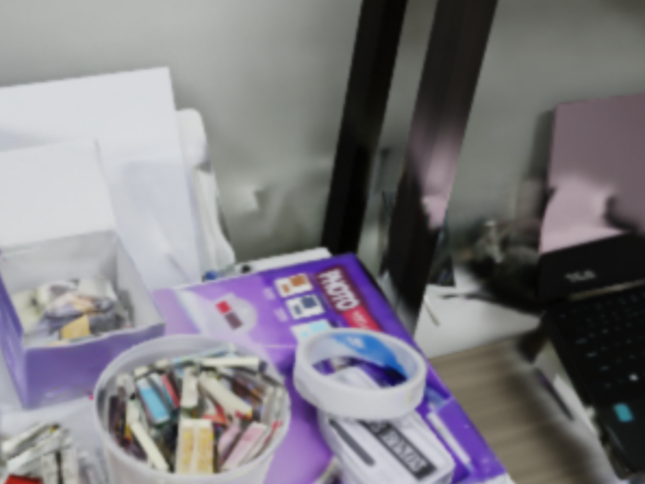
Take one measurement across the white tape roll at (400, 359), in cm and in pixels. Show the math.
Physical size ≈ 8.6 cm
Edge pixels: (295, 363), (425, 384)
Size in pixels = √((425 − 295)² + (384 − 363)²) = 132 px
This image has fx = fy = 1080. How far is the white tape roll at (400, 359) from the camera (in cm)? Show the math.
Depth = focal length × physical size / size in pixels = 1080 × 8.6 / 132 = 70.4 cm
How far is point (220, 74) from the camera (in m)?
0.969
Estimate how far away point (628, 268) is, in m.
1.270
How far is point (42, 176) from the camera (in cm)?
78.1
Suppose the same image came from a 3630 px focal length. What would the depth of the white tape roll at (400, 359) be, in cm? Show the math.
Depth = focal length × physical size / size in pixels = 3630 × 8.6 / 132 = 236.5 cm
